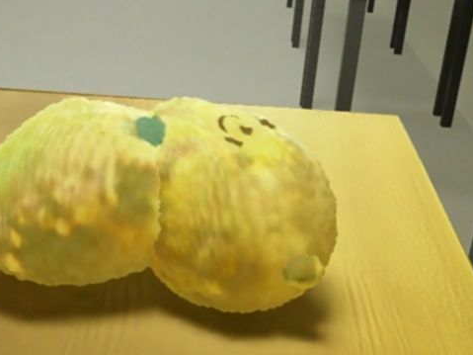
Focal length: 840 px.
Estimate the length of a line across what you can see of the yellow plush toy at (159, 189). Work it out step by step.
Physical size: about 10.2 cm
Endpoints: (148, 266), (173, 98)
Size in the image = sqrt((173 - 148)^2 + (266 - 98)^2) = 170 px
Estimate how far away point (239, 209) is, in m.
0.431
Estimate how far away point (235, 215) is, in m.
0.430
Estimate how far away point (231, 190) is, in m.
0.432
